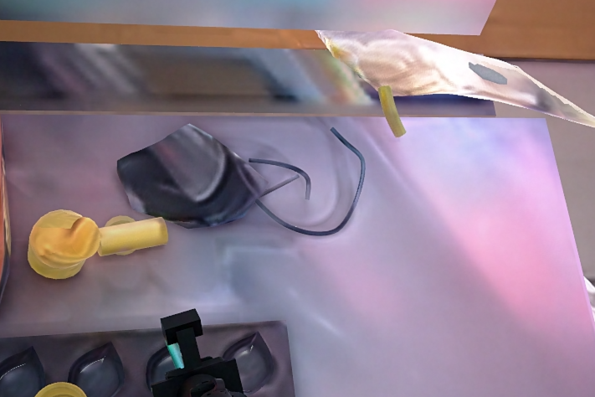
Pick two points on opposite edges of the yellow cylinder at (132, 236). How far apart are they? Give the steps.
True size ~ 5.0 cm
Edges: (131, 218), (133, 252)
Size in pixels = sqrt((133 - 131)**2 + (252 - 218)**2) = 34 px
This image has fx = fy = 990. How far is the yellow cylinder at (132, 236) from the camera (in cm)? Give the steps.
Distance = focal length * true size / size in pixels = 990 * 5.0 / 34 = 145.6 cm
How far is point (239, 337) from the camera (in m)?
1.344
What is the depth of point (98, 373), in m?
1.299
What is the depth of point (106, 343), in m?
1.301
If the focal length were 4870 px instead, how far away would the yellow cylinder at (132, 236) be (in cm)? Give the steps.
Distance = focal length * true size / size in pixels = 4870 * 5.0 / 34 = 716.2 cm
